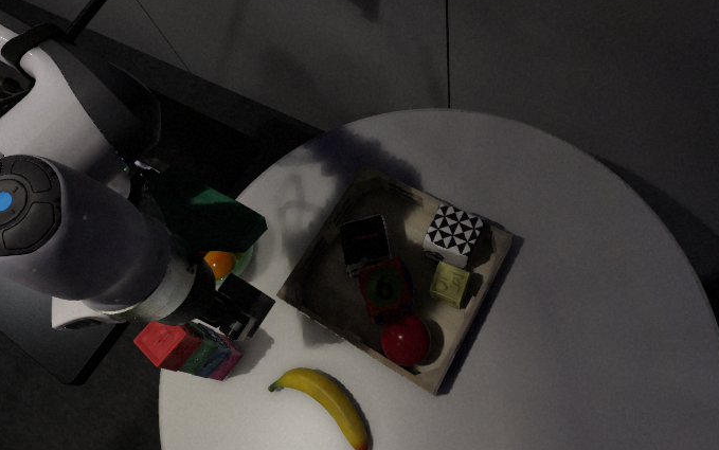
Can you tell me which is farther away, the red cube located at (176, 351) or the spot at pixel (581, 244)?
the spot at pixel (581, 244)

In this picture, how far from the camera is the spot at pixel (253, 108)?
approx. 243.8 centimetres

Please compute the straight-line distance between the yellow cube located at (448, 275) and the banana located at (354, 432).
approx. 27.3 centimetres

